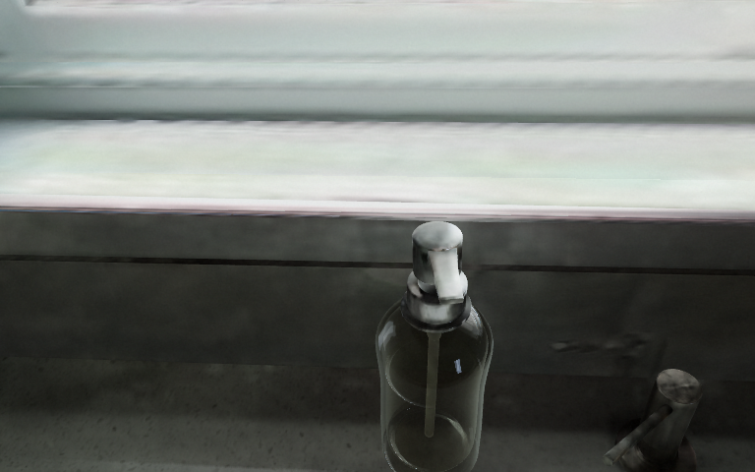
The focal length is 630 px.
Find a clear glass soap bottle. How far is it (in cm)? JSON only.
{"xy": [440, 428], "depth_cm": 37.2}
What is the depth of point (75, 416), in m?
0.469
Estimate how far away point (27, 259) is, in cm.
44.8
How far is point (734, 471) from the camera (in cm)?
41.9
